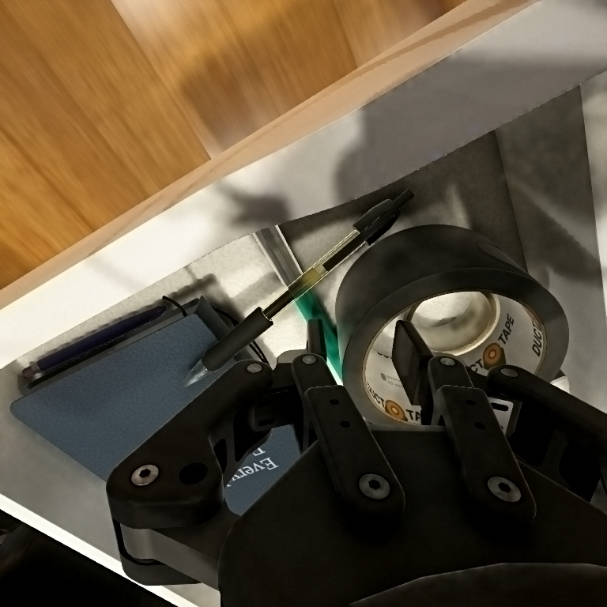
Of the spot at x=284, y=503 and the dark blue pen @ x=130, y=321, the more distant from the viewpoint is the dark blue pen @ x=130, y=321.
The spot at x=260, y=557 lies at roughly 63 millimeters from the camera.
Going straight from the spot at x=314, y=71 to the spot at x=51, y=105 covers 425 millimeters.
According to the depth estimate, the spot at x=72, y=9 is 518 millimeters from the camera.
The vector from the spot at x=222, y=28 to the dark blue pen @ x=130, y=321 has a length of 535 millimeters.
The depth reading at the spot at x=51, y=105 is 582 millimeters.
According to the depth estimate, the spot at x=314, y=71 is 563 millimeters from the camera.
